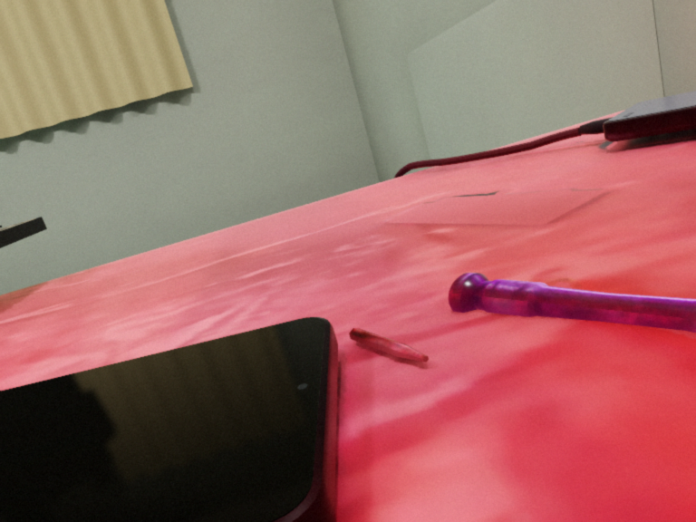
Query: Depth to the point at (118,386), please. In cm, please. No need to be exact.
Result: 14
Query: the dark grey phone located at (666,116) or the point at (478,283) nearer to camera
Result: point at (478,283)
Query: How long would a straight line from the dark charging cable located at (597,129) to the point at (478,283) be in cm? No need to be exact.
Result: 24
